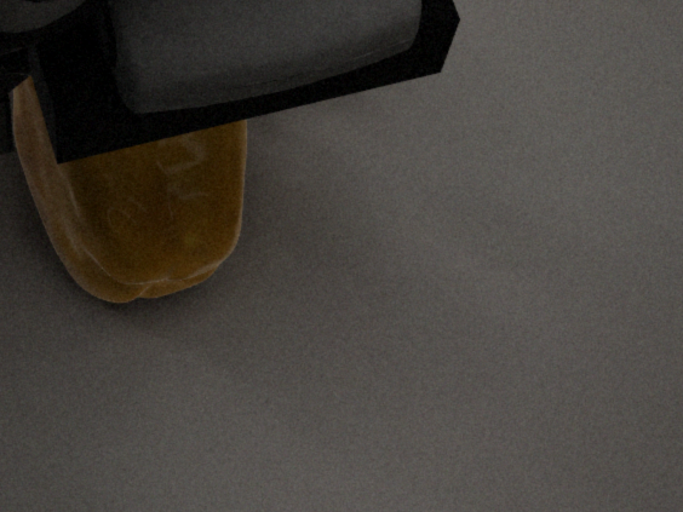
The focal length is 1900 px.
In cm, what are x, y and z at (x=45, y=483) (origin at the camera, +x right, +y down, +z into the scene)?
(-9.1, 7.0, 58.4)

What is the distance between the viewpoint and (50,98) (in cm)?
39.4

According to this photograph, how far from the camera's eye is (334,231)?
24.68 inches

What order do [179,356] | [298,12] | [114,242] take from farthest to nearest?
[179,356]
[114,242]
[298,12]

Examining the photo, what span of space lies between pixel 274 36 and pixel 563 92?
0.962 ft

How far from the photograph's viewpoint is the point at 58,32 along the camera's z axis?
31.3 cm

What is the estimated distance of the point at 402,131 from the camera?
0.644 m

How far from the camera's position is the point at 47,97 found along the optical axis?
15.66 inches

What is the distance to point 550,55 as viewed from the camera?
0.662 m

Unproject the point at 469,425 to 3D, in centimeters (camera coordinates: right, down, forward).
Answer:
(4.1, 5.4, 60.7)

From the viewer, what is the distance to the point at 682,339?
2.057ft

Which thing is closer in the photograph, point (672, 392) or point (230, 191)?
point (230, 191)

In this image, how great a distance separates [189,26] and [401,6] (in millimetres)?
44

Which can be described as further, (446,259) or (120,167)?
(446,259)

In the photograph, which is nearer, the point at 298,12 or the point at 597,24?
the point at 298,12

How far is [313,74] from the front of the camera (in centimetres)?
38.8

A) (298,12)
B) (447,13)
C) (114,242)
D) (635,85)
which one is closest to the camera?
(298,12)

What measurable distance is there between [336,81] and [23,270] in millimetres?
218

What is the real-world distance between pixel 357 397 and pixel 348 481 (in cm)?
2.8

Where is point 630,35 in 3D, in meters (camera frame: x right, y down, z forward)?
(0.102, -0.078, 0.669)

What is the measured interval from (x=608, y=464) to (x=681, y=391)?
36mm

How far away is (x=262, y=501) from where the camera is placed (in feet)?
1.934

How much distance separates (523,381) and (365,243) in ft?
0.226
